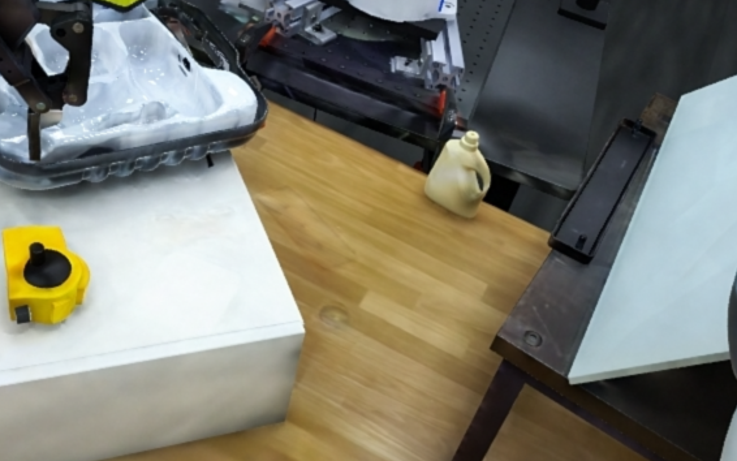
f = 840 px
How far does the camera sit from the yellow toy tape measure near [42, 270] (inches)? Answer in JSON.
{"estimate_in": 21.5}

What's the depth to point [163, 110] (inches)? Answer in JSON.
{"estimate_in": 26.2}

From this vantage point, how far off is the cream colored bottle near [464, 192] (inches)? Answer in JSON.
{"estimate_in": 35.1}

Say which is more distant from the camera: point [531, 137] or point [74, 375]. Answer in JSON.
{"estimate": "point [531, 137]"}

